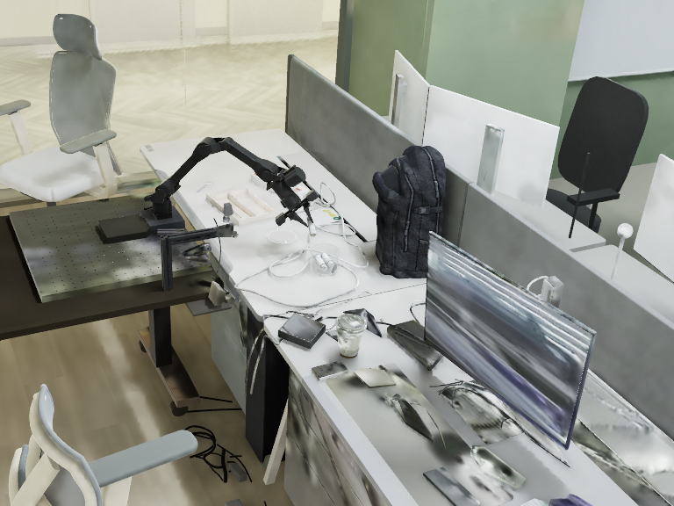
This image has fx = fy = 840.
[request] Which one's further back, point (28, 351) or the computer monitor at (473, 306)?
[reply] point (28, 351)
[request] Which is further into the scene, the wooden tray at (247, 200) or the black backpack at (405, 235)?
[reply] wooden tray
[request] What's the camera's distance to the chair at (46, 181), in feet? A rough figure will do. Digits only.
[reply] 14
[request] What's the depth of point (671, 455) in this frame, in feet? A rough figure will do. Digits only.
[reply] 7
